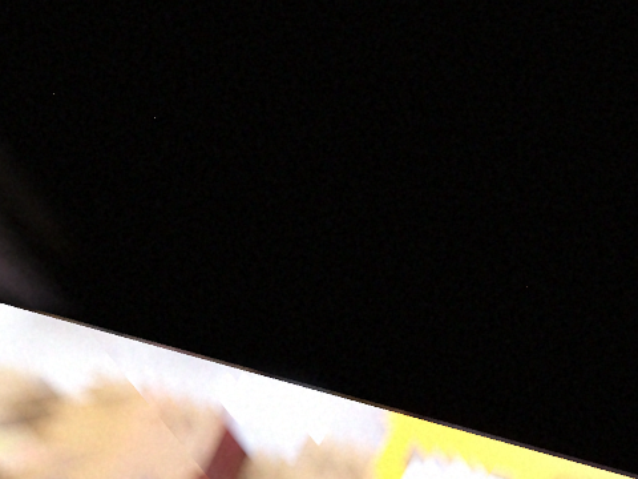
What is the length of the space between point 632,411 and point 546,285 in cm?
86.9

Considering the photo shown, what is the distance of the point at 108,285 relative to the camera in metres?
2.58

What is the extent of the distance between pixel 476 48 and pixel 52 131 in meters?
1.66

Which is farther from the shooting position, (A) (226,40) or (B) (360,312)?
(B) (360,312)

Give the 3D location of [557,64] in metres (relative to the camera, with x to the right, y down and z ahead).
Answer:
(0.569, -0.416, 0.950)

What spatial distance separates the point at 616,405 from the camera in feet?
5.64

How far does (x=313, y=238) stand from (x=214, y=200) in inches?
16.84

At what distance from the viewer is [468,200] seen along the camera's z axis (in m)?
1.29

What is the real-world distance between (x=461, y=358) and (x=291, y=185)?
1118 mm

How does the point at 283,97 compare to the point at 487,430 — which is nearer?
the point at 283,97

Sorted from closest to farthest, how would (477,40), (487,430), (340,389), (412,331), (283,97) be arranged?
1. (477,40)
2. (283,97)
3. (412,331)
4. (487,430)
5. (340,389)

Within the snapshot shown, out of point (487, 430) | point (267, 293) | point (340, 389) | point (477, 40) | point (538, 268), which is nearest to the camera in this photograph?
point (477, 40)

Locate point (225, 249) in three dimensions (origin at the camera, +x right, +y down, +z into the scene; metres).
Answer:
(-0.419, 0.046, 1.928)

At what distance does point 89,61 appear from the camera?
1.46m

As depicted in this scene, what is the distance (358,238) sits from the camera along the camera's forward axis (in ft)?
5.20

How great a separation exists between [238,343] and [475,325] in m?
1.44

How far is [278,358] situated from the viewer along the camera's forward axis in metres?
2.50

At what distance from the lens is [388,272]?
165.0 cm

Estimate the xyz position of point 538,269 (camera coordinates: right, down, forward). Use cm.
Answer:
(75.7, 10.4, 137.5)

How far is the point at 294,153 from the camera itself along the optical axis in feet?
4.64

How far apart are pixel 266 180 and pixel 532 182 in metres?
0.90

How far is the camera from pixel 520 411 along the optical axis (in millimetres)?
2008

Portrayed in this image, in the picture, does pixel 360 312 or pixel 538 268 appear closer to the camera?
pixel 538 268
